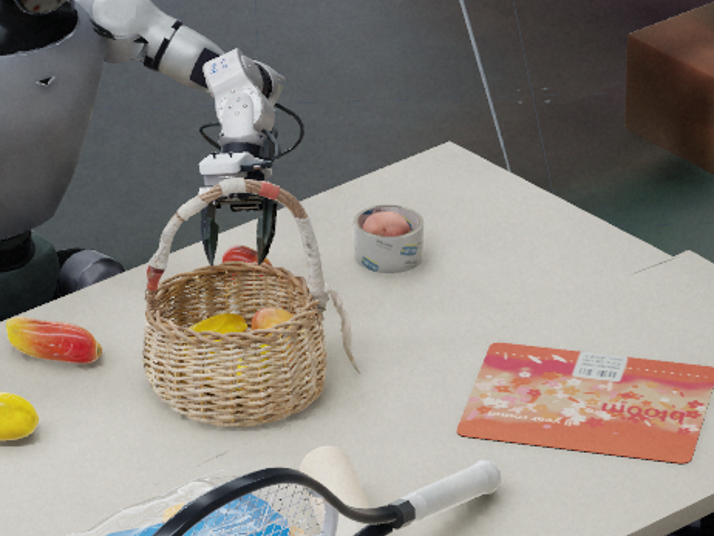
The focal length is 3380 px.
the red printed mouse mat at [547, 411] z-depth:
3.8 metres
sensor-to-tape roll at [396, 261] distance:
4.1 metres
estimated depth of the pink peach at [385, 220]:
4.1 metres
